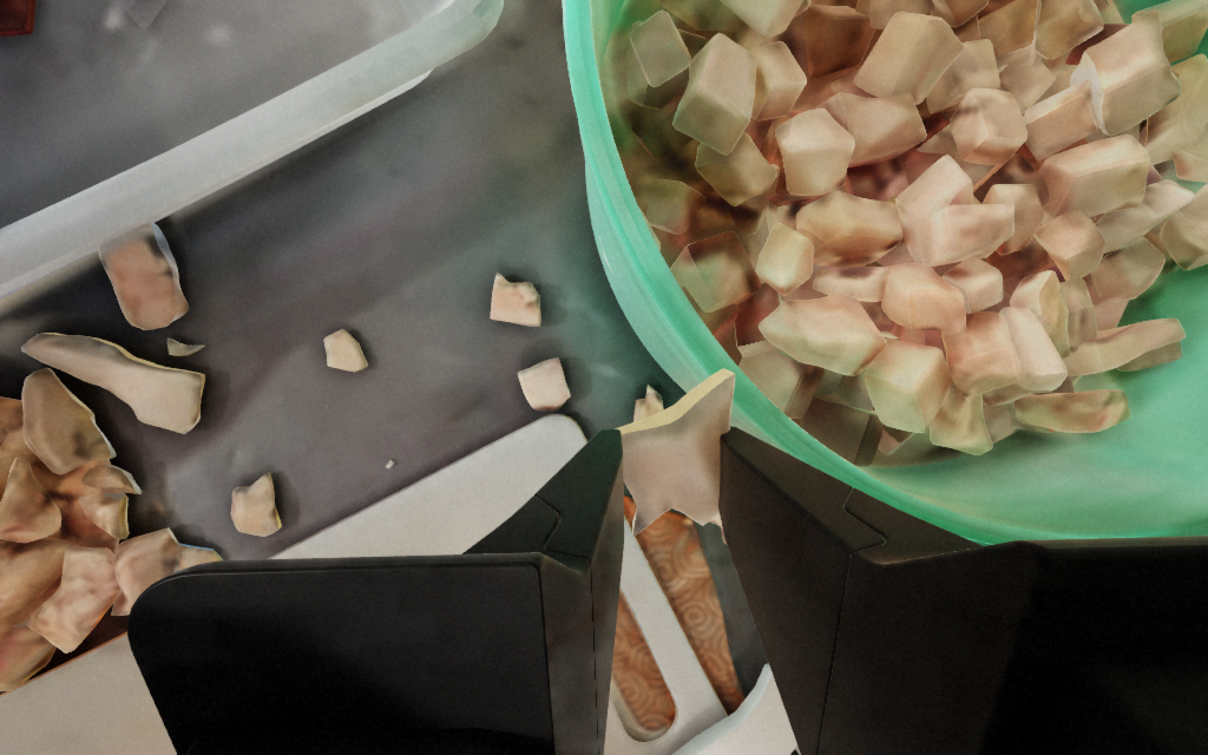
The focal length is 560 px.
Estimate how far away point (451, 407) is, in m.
0.271
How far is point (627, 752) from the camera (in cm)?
27.5
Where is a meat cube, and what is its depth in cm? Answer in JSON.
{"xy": [976, 360], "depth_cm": 16.9}
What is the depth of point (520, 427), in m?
0.276
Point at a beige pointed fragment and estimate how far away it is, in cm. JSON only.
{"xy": [681, 457], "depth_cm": 10.3}
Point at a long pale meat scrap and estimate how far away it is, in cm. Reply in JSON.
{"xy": [164, 402], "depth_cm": 24.6}
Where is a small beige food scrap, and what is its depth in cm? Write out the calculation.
Pixel: (261, 522)
Opposite edges: (249, 486), (259, 535)
Size in the image = √((259 − 249)² + (535 − 486)²) = 50 px
Real size ≈ 2.3 cm
Depth = focal length × real size / size in the image = 560 × 2.3 / 50 = 25.8 cm
